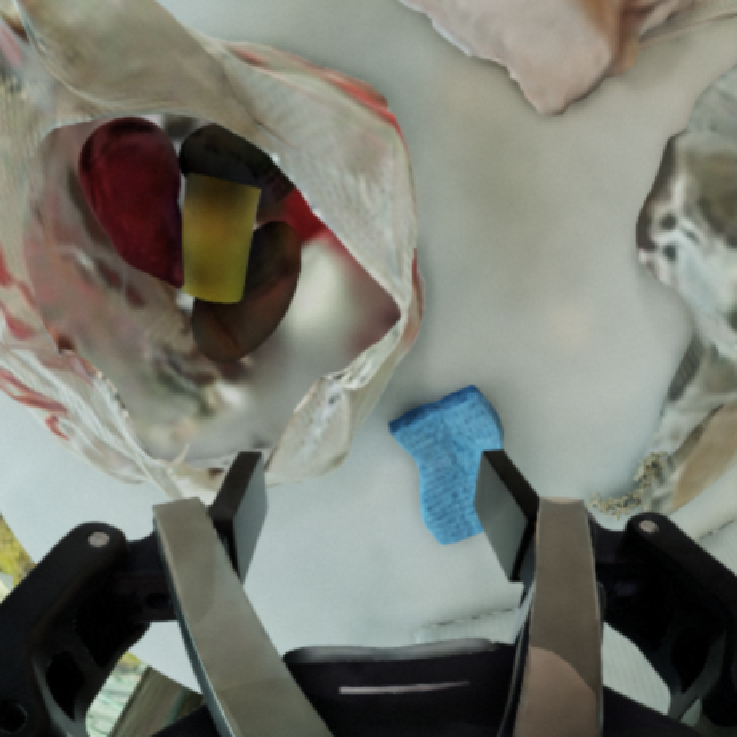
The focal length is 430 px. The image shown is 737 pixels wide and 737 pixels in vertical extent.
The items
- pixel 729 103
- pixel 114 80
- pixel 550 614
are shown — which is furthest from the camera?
pixel 729 103

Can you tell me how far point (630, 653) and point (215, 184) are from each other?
0.439m

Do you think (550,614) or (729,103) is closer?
(550,614)

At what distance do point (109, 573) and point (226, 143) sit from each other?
231 mm

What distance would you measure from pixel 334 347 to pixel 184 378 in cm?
11.2

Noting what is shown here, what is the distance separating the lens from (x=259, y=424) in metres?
0.290

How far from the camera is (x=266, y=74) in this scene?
0.176 m

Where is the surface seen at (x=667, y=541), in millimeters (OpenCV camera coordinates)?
(63, 38, 70)

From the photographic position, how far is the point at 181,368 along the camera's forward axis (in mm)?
281

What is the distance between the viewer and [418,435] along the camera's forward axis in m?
0.264

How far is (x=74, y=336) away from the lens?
0.282 metres

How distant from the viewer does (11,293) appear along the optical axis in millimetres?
173

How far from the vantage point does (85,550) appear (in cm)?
6.6

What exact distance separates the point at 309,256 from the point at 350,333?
0.054 meters

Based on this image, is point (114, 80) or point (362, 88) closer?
point (114, 80)

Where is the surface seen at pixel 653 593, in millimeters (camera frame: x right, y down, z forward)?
(70, 57, 79)

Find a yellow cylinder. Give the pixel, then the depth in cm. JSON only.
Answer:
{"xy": [224, 223], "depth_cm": 20.7}

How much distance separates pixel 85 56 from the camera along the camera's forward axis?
0.100 meters

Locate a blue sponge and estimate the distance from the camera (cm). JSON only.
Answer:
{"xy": [450, 512], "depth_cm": 28.4}
